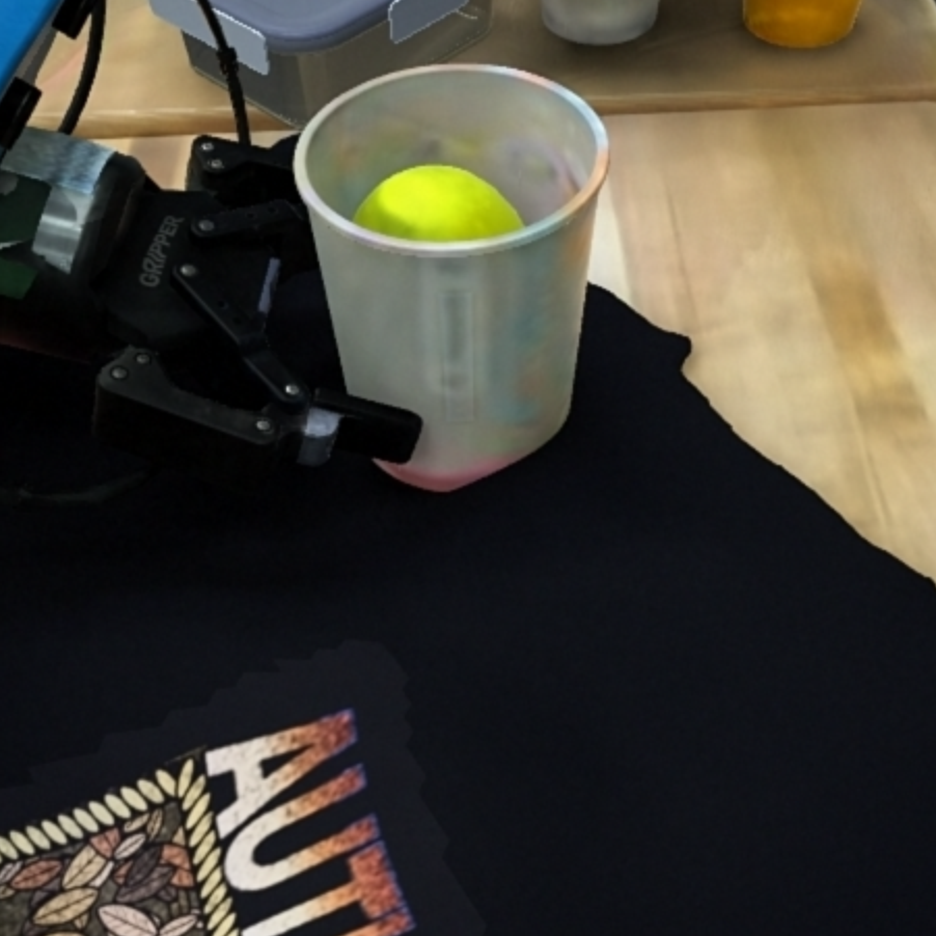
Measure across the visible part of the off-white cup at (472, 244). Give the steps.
Real size ≈ 13.6 cm
Opposite edges: (428, 66), (525, 456)
Size in the image = √((525 - 428)² + (456 - 66)²) = 402 px
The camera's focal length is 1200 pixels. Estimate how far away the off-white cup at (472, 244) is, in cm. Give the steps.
Distance = focal length × real size / size in the image = 1200 × 13.6 / 402 = 40.6 cm
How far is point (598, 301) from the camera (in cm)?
50.5
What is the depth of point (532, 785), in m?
0.36
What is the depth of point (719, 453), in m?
0.45
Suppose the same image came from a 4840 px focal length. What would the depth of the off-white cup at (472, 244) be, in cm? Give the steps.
Distance = focal length × real size / size in the image = 4840 × 13.6 / 402 = 163.7 cm
